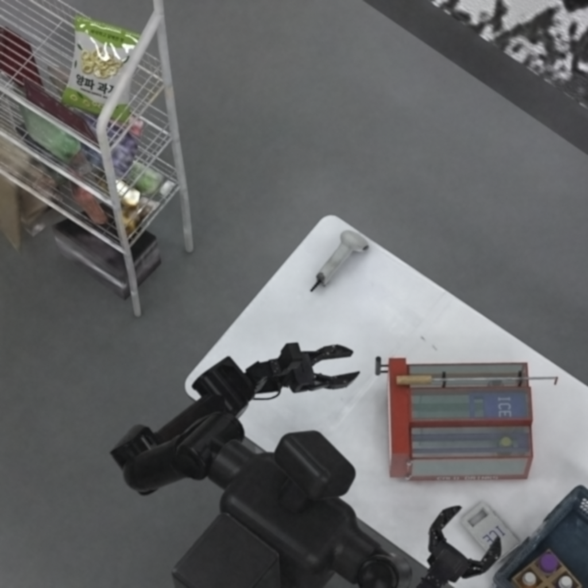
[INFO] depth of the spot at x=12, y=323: 5.53 m
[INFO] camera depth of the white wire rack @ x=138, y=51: 4.51 m
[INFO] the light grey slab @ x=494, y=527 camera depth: 4.45 m
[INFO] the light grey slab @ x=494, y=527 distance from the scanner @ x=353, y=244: 0.78 m
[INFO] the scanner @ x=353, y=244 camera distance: 4.69 m
